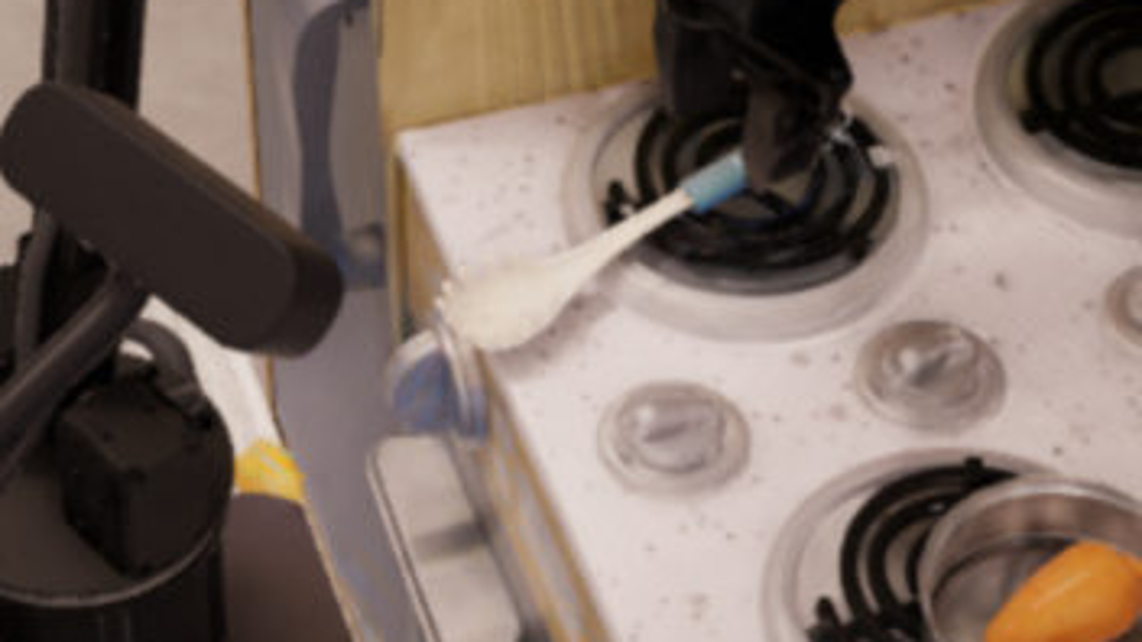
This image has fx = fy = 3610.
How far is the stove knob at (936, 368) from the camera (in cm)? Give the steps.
Actual size ≈ 3.7 cm
Edge pixels: (873, 368), (978, 368)
Size in pixels = 978 - 873 = 105 px
Distance from the camera = focal length * actual size / size in pixels = 3610 * 3.7 / 105 = 127.2 cm
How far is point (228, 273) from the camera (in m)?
0.80
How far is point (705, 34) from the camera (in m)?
1.24
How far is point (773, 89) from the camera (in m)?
1.21
